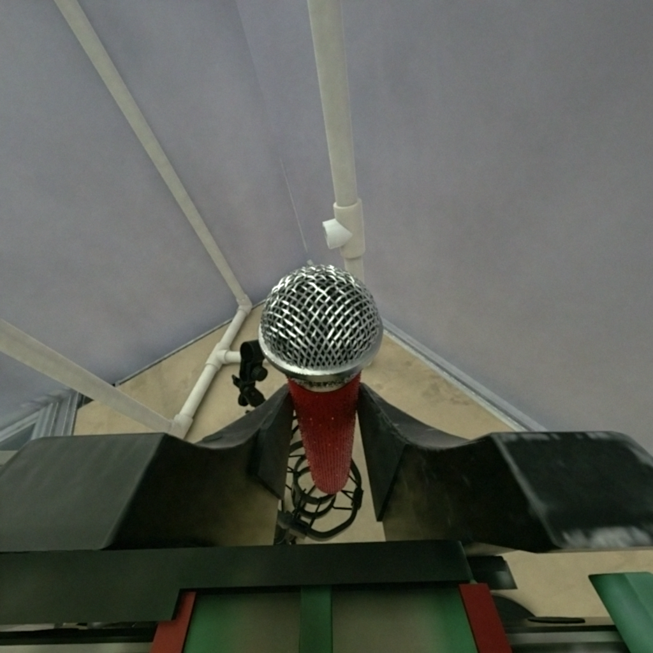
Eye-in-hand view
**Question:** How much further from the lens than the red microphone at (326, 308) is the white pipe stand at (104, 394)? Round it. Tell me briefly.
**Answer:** 26 cm, approximately.

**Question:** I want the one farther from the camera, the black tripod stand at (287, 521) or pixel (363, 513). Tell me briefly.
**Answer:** That's pixel (363, 513).

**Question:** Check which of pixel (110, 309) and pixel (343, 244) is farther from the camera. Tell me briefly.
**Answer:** My answer is pixel (110, 309).

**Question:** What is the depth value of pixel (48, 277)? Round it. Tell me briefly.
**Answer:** The depth is 50 cm.

